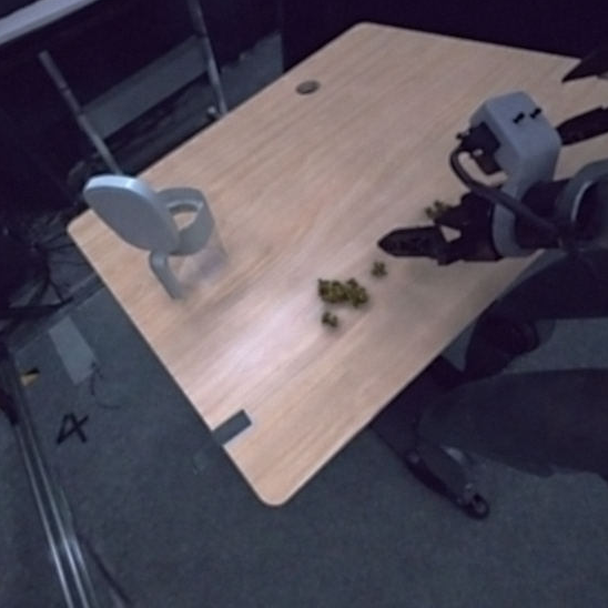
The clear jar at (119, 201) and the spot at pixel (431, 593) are 0.993 m apart.
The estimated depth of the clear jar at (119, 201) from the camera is 0.241 m.
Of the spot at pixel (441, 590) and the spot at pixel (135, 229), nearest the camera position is the spot at pixel (135, 229).
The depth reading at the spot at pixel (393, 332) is 0.343 m.
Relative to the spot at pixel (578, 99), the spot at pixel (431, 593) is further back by 0.098 m.
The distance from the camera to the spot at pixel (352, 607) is 0.618 m.
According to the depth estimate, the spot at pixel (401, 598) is 0.634 m from the camera.
